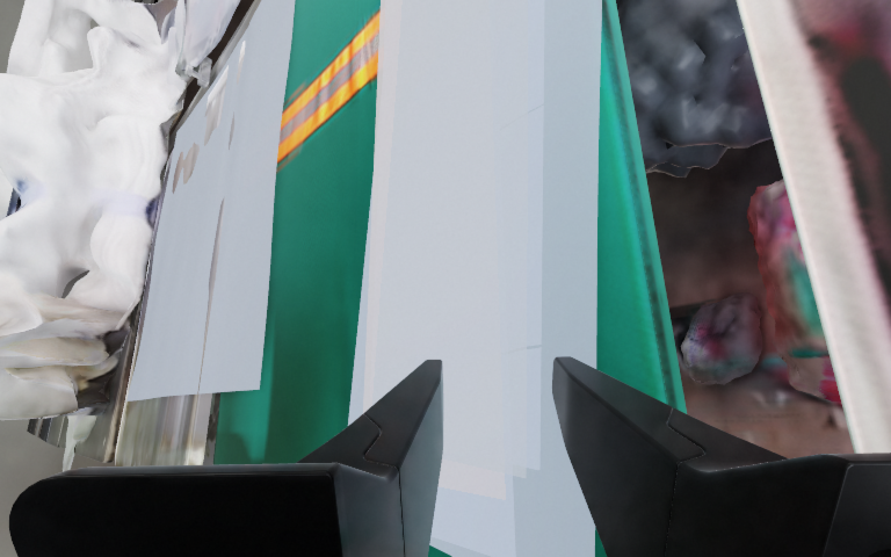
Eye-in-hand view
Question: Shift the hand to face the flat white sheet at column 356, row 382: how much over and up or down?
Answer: 6 cm to the left, 7 cm down

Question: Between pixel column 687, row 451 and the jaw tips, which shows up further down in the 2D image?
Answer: Pixel column 687, row 451

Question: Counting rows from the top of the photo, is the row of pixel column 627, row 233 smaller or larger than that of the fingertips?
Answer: Smaller

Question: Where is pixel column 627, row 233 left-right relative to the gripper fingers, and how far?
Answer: 5 cm to the right

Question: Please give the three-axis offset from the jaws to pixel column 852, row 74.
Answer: 9 cm to the right, 7 cm up, 3 cm forward

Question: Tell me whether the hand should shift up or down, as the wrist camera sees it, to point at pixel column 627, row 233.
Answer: Up

